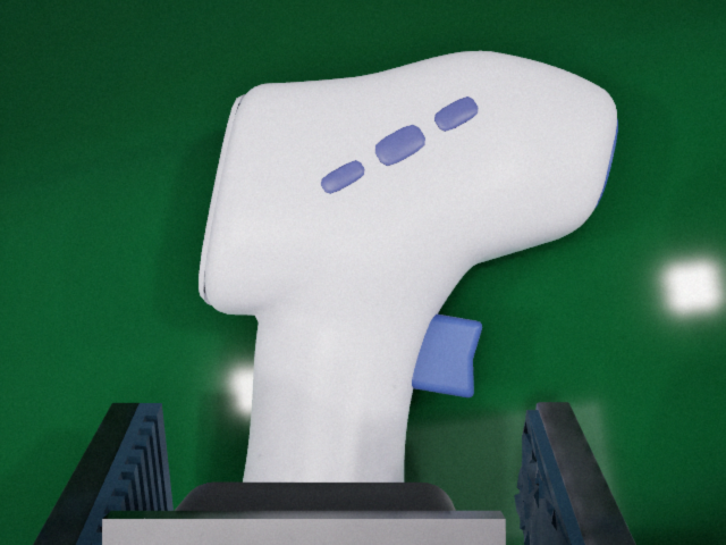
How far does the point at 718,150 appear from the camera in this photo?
216mm

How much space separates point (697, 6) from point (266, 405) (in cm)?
15.0

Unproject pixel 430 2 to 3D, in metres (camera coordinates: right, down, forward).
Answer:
(0.017, -0.070, 0.220)

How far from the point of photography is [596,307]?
0.691ft

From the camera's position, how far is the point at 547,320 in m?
0.210

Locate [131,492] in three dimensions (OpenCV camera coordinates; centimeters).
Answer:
(-3.6, 3.4, 13.1)

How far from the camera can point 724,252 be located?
0.697 ft

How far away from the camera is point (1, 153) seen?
21.4 cm

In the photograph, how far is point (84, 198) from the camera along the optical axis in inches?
8.39

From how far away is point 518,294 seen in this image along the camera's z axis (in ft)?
0.692

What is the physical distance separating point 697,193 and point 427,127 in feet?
0.262

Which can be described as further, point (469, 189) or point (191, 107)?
point (191, 107)

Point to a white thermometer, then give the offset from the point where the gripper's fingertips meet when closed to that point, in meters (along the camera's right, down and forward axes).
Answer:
(387,214), offset (0.009, -0.046, 0.020)

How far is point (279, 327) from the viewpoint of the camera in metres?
0.181

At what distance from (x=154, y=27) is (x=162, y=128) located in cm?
2.7

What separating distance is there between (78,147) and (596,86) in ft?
0.414

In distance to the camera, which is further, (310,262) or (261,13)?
(261,13)
